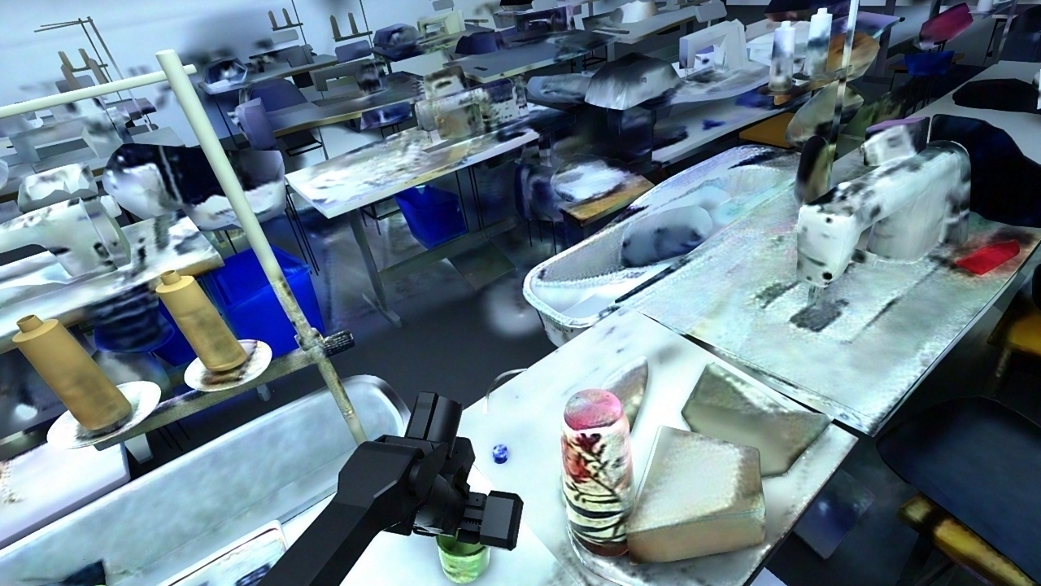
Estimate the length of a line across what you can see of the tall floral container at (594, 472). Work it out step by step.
True size: about 9.0 cm
Edges: (561, 476), (633, 469)
Apparent size = sqrt((633 - 561)^2 + (476 - 469)^2) = 72 px
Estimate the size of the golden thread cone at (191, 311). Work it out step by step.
True size: about 13.1 cm
Edges: (164, 272), (231, 368)
Apparent size = sqrt((231 - 164)^2 + (368 - 272)^2) = 117 px
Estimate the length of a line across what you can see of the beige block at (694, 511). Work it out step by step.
True size: about 17.1 cm
Edges: (686, 430), (699, 556)
Apparent size = sqrt((699 - 686)^2 + (556 - 430)^2) = 127 px
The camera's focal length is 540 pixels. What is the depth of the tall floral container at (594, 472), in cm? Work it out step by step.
Depth = focal length * true size / apparent size = 540 * 9.0 / 72 = 67.5 cm
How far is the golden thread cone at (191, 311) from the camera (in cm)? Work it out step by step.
Depth = focal length * true size / apparent size = 540 * 13.1 / 117 = 60.5 cm
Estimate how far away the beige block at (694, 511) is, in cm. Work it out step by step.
Depth = focal length * true size / apparent size = 540 * 17.1 / 127 = 72.7 cm
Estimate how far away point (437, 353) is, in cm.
228.5
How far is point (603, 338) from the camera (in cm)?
110.9
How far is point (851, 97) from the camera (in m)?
1.634
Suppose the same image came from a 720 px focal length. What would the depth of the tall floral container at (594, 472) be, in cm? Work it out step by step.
Depth = focal length * true size / apparent size = 720 * 9.0 / 72 = 90.0 cm
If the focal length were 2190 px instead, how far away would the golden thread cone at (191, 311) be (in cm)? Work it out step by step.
Depth = focal length * true size / apparent size = 2190 * 13.1 / 117 = 245.2 cm
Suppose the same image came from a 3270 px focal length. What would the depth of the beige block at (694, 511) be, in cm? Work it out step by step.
Depth = focal length * true size / apparent size = 3270 * 17.1 / 127 = 440.3 cm
